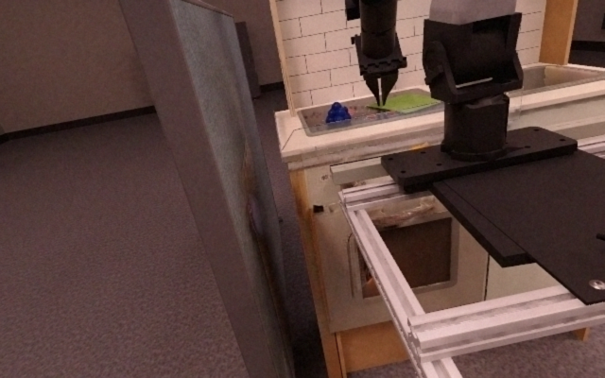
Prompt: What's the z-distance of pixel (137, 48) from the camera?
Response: 342 millimetres

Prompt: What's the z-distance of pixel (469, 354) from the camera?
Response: 881 millimetres

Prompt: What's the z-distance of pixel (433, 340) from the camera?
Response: 207 millimetres

